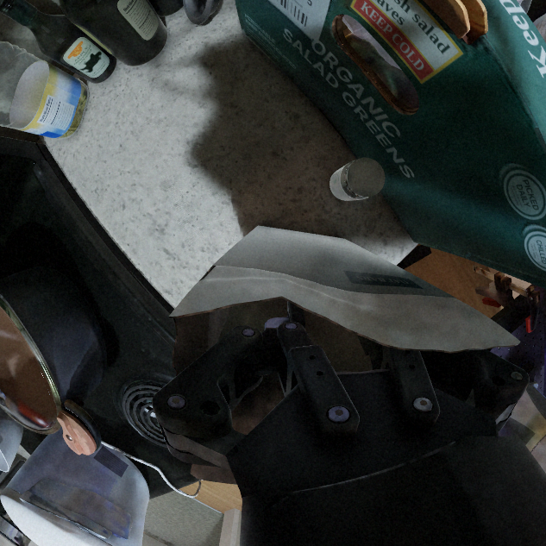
> I'm wondering how far the olive oil bottle at (x=115, y=24) is from the spot at (x=489, y=184).
16.2 in
> Work out whether the olive oil bottle at (x=115, y=24) or the black pot at (x=51, y=298) is the more distant one.
the black pot
> Find the depth of the spot at (x=74, y=100).
11.7 in
> Tell me the distance from the camera to the spot at (x=142, y=78).
12.8 in
> Depth to the container at (x=128, y=492), please.
13.7 in
> For this image, is the spot at (x=447, y=77) less than 2.4 in away from the camera? (Y/N)
N
> Can you tell if the spot at (x=87, y=368) is closer to the camera than the spot at (x=489, y=184)? (Y/N)
N
